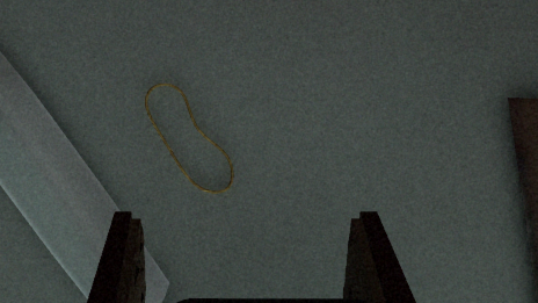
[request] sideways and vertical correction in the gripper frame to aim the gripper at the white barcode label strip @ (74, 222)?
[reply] 3 in to the left, 4 in down
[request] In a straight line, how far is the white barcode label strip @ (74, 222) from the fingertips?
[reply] About 7 in
